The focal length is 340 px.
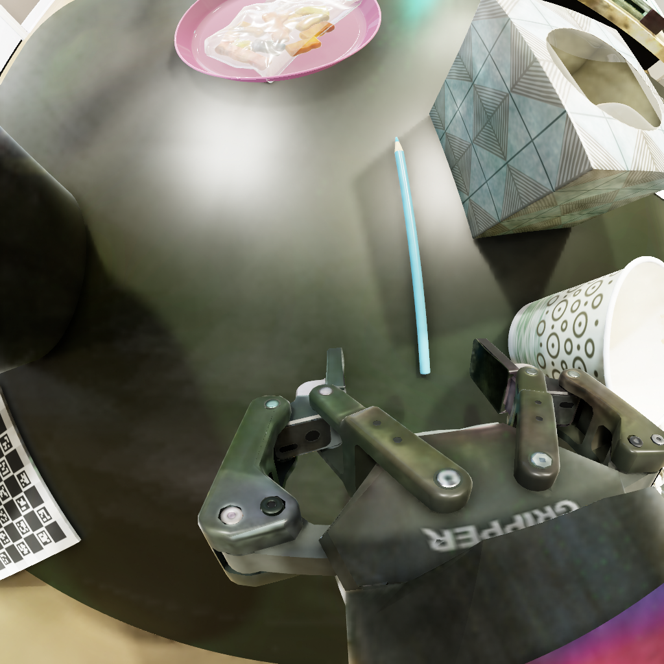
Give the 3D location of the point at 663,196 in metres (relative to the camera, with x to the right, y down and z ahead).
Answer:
(0.383, -0.157, 0.227)

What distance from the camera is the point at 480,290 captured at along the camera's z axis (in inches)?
8.82

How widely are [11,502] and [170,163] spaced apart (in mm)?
359

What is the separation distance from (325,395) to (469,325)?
0.495 feet

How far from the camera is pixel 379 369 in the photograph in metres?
0.222

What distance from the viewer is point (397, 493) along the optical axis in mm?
73

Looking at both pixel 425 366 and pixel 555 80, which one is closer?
pixel 555 80

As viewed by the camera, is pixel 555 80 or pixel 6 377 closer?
pixel 555 80

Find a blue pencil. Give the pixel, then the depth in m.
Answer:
(419, 304), 0.216 m

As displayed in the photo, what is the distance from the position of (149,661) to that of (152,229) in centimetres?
41.1

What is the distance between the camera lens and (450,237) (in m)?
0.223

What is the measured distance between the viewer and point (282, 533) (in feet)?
0.214

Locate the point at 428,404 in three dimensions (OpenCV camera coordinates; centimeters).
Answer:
(6.7, 5.1, 22.3)

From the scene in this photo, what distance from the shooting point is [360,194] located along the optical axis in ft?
0.728

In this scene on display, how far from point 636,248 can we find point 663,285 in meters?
0.168

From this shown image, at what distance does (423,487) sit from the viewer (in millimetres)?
67

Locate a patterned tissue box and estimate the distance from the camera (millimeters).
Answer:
[560,95], 92 millimeters

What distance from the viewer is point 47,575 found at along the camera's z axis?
21.5 centimetres

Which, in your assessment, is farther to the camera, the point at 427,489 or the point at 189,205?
the point at 189,205
